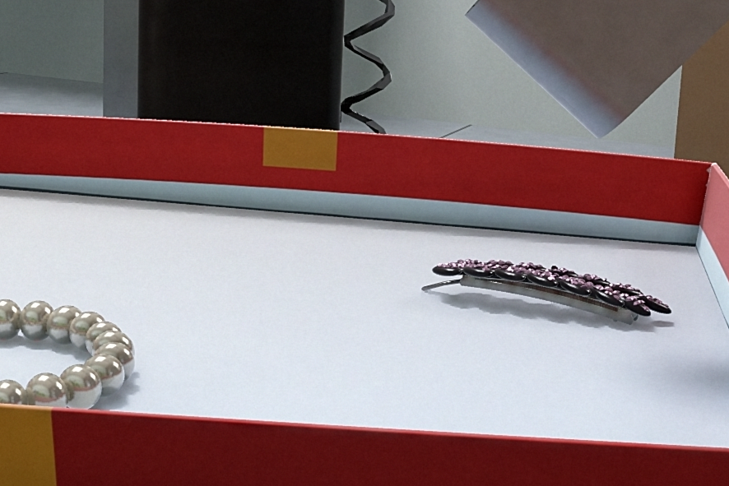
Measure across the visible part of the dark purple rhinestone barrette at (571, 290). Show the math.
Actual size: about 6.4 cm
Edge pixels: (432, 268), (669, 307)
Size in the image = sqrt((669 - 432)^2 + (307 - 268)^2) = 240 px
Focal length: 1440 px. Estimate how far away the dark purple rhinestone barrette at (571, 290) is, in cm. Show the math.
Distance = focal length * actual size / size in the image = 1440 * 6.4 / 240 = 38.4 cm
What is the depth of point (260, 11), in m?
0.952
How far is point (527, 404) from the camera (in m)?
0.317
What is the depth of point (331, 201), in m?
0.488
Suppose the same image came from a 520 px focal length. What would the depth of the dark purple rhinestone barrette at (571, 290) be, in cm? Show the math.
Distance = focal length * actual size / size in the image = 520 * 6.4 / 240 = 13.9 cm
